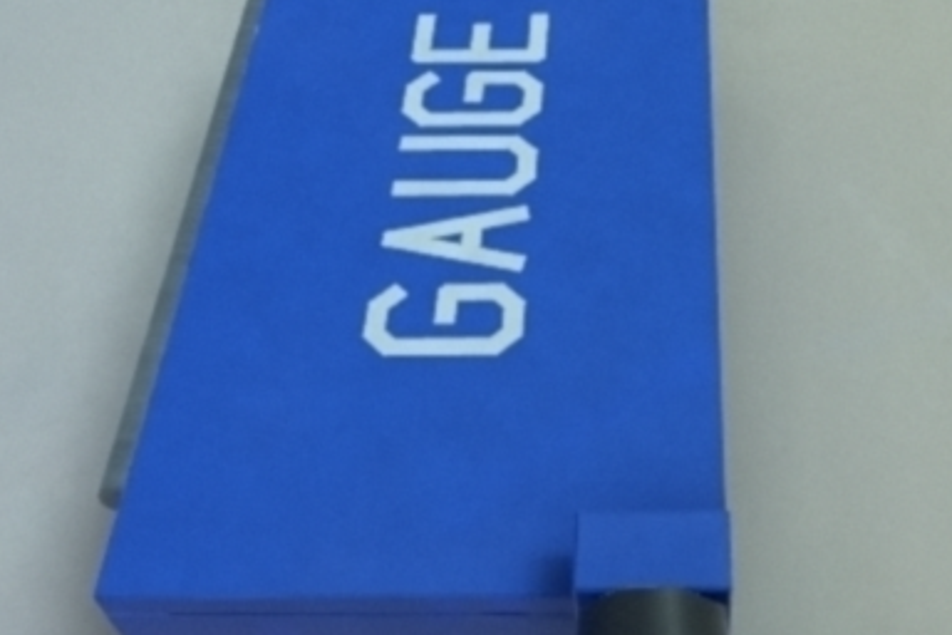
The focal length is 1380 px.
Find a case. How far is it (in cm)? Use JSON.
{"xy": [521, 514], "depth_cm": 13.5}
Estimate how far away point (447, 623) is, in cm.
13.4
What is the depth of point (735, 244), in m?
0.199
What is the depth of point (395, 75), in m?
0.176
